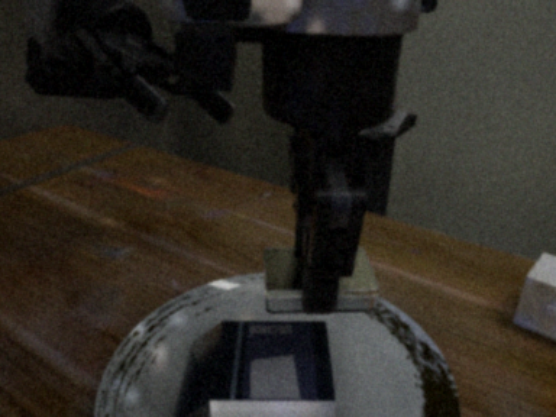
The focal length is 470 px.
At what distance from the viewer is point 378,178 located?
0.937 metres

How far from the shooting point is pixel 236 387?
0.312m

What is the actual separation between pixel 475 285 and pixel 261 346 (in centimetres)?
25.5

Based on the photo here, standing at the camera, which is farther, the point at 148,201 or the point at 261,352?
the point at 148,201

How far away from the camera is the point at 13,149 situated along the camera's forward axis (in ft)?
2.738

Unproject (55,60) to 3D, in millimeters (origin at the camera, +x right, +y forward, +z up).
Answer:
(-220, 469, 147)

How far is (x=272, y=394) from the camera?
30.6cm

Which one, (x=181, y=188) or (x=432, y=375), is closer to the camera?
(x=432, y=375)

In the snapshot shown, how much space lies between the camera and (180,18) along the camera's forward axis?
21.6 centimetres

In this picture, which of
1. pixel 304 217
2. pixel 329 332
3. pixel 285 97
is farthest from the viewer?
pixel 329 332

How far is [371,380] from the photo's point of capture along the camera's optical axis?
364 mm

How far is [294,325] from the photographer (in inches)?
14.44

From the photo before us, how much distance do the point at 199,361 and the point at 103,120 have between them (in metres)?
0.837

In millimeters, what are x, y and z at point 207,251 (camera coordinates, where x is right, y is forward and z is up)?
(-80, 537, -49)

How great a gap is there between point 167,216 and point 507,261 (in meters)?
0.415

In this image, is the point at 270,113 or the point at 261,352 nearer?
the point at 270,113

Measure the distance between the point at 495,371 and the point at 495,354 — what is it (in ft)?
0.069

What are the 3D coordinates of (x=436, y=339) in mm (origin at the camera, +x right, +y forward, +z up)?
(139, 408, -115)

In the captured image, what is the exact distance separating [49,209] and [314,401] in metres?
0.479

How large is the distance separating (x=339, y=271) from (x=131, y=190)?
1.633 ft

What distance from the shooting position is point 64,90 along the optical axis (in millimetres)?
468

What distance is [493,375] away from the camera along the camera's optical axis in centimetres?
37.1

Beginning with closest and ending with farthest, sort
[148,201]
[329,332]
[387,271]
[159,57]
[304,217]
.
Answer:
1. [304,217]
2. [329,332]
3. [159,57]
4. [387,271]
5. [148,201]
